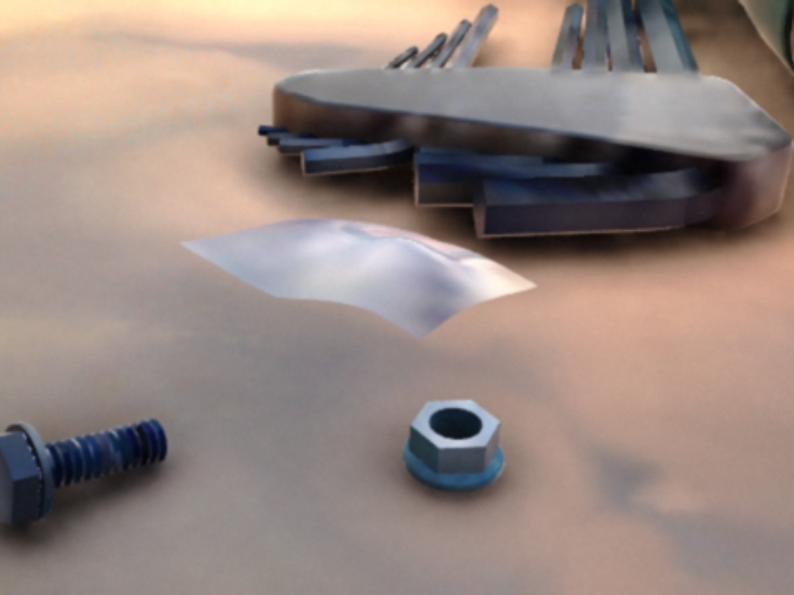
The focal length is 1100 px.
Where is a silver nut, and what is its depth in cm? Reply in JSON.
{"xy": [468, 445], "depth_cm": 13.4}
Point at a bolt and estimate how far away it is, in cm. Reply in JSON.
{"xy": [30, 481], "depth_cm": 12.4}
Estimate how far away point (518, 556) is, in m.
0.127
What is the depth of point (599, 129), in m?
0.202
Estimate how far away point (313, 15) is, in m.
0.324
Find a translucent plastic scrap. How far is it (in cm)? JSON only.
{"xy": [429, 291], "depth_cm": 16.8}
